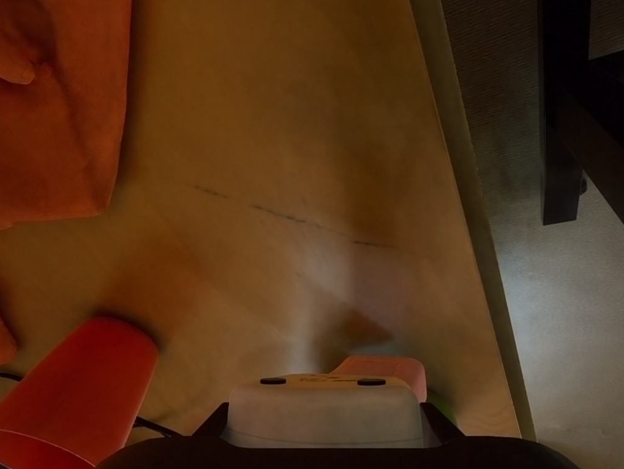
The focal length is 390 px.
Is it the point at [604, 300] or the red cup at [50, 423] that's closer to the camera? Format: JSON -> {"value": "red cup at [50, 423]"}
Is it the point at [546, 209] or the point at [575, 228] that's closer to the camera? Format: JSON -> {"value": "point at [546, 209]"}
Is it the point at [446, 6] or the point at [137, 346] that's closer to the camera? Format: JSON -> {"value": "point at [137, 346]"}
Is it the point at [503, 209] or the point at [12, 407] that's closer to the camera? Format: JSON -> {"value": "point at [12, 407]"}
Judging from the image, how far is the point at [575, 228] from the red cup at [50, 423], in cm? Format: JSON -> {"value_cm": 115.4}
